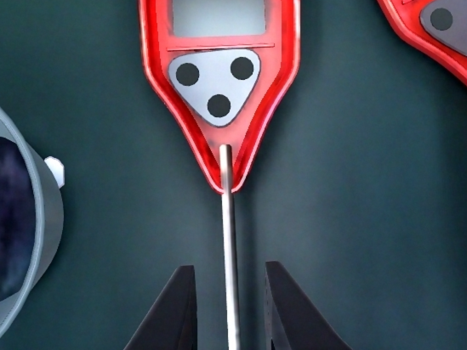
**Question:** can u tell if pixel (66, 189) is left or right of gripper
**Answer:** Left.

